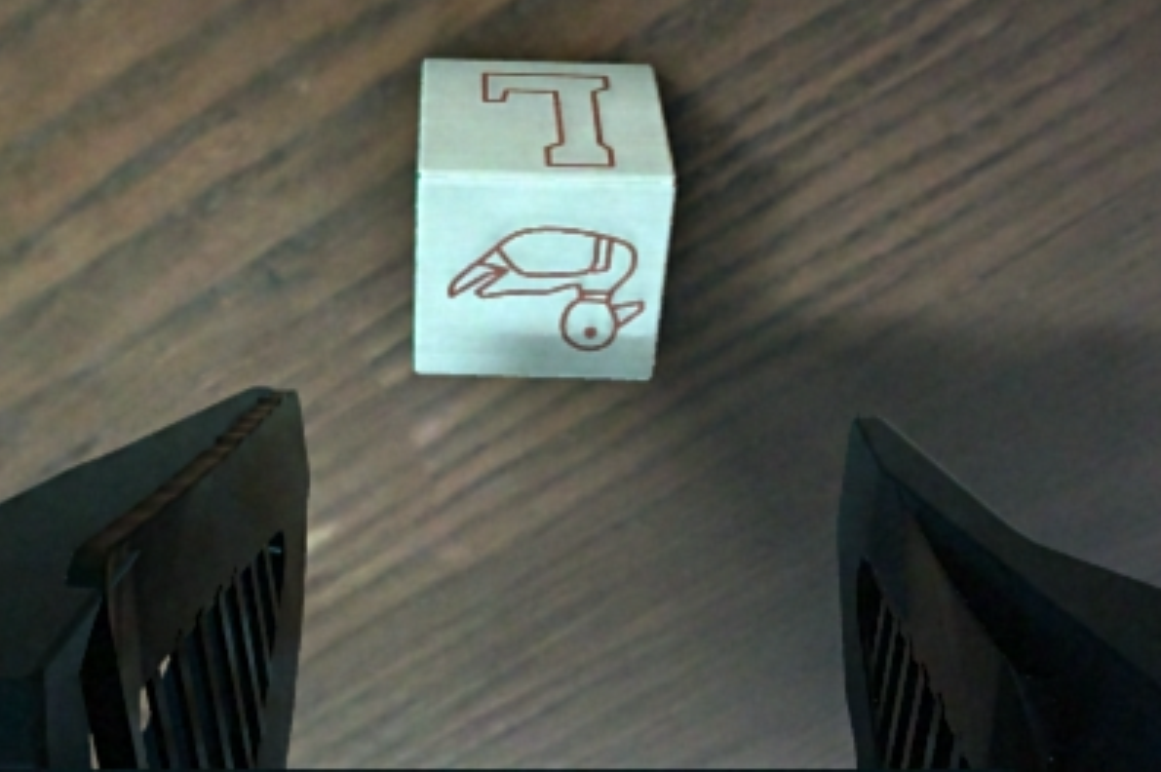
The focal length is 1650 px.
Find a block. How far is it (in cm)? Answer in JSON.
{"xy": [516, 206], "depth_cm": 19.0}
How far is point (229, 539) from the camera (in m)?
0.127
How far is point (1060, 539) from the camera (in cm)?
26.0
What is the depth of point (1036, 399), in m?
0.243
